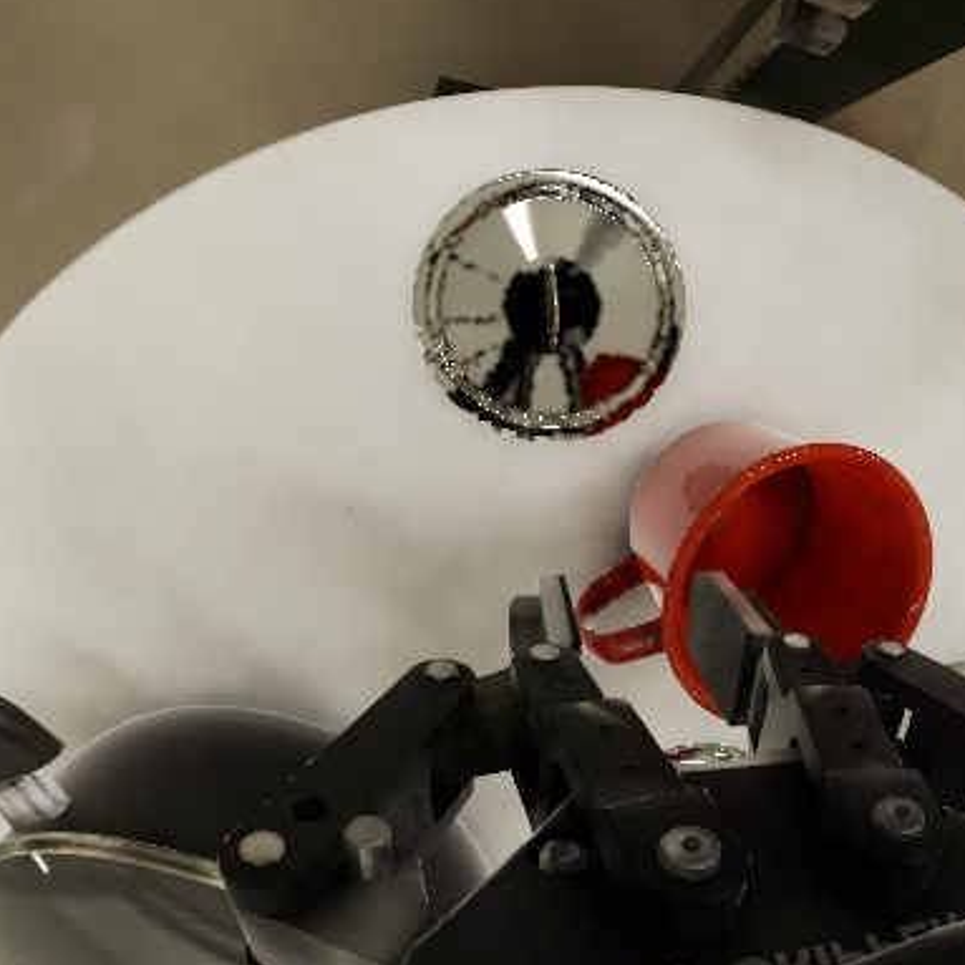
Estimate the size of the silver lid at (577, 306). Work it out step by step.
Physical size ≈ 10.1 cm
Edge pixels: (411, 306), (687, 306)
Size in pixels = 687 − 411 = 276 px
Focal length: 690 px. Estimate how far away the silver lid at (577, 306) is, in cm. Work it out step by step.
Depth = focal length × physical size ÷ size in pixels = 690 × 10.1 ÷ 276 = 25.2 cm
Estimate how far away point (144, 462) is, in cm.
26.5
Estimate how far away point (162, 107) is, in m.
0.891
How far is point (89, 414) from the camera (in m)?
0.261
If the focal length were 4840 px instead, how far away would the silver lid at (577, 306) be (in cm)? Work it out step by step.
Depth = focal length × physical size ÷ size in pixels = 4840 × 10.1 ÷ 276 = 177.1 cm
